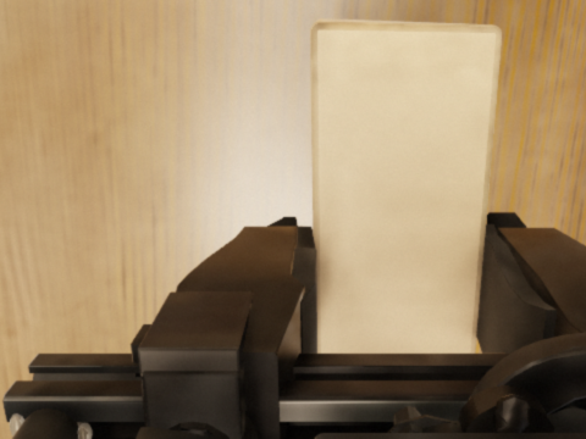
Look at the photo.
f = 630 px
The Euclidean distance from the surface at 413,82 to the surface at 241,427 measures 5.9 cm.
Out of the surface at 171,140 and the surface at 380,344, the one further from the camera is the surface at 171,140.
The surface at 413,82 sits 10.0 cm from the camera.
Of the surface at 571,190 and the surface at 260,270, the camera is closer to the surface at 260,270.
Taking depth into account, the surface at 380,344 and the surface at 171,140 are 12.1 cm apart.
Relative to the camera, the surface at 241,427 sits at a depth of 7.1 cm.
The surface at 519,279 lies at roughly 9.3 cm from the camera.
